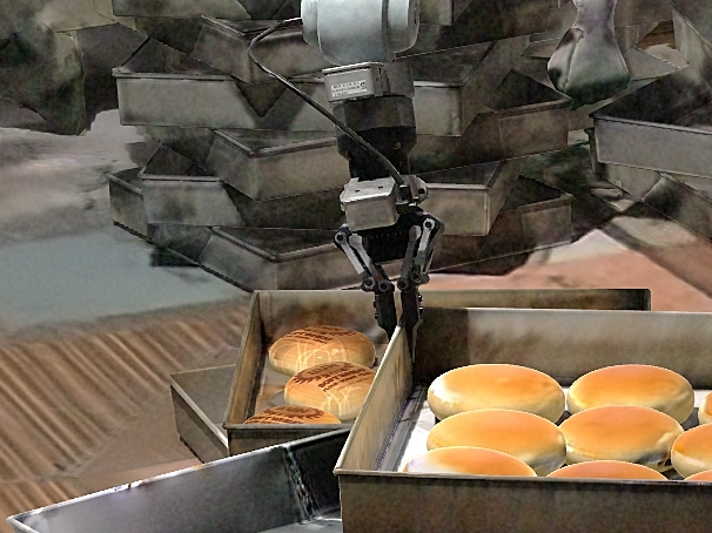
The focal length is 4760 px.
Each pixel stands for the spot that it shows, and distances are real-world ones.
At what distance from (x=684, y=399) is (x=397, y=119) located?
343 millimetres

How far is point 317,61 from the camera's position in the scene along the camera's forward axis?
204.14 inches

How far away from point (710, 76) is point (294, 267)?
622 millimetres

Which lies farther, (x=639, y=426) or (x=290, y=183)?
(x=290, y=183)

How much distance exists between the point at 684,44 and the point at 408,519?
2.020 metres

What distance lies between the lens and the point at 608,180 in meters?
5.594

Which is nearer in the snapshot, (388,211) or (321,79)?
(388,211)

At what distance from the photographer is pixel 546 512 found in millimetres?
3687

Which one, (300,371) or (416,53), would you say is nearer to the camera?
(300,371)

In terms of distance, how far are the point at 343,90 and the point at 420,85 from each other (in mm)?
1165

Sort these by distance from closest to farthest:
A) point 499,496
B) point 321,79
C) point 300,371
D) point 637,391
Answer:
point 499,496 < point 637,391 < point 300,371 < point 321,79

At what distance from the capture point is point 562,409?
398.1 centimetres

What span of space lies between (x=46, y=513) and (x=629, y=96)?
5.577 feet

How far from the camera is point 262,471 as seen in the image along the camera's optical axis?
4.101m

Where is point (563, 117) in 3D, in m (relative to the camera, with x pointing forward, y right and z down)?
(5.306, 0.231, -0.165)

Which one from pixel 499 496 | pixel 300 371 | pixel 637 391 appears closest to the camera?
pixel 499 496

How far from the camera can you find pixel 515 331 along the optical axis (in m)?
4.072

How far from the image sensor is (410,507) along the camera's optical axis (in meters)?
3.705

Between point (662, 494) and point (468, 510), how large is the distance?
0.152 m

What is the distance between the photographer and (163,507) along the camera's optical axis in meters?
4.047

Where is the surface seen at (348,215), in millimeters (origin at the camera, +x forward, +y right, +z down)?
(3991, -6, -43)

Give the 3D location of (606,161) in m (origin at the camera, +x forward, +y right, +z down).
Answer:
(5.470, 0.288, -0.120)

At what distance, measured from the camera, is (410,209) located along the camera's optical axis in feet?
13.109
